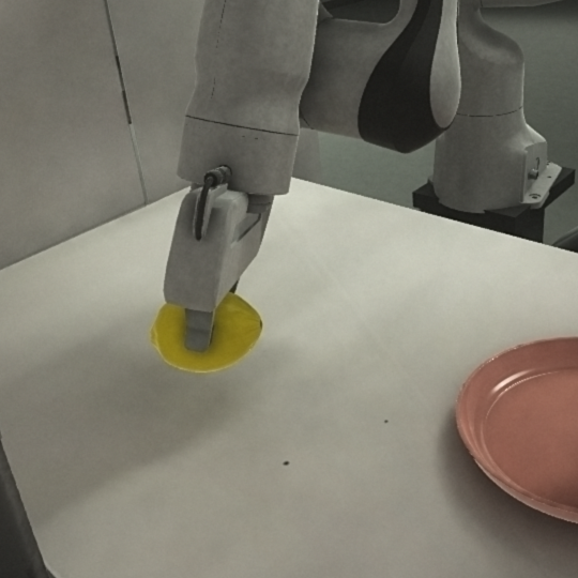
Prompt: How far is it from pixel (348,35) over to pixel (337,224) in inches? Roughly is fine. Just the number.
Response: 15

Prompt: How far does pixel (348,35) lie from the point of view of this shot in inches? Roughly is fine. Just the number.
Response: 20

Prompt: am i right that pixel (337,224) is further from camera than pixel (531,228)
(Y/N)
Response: N

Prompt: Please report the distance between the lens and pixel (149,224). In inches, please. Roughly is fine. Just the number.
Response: 37

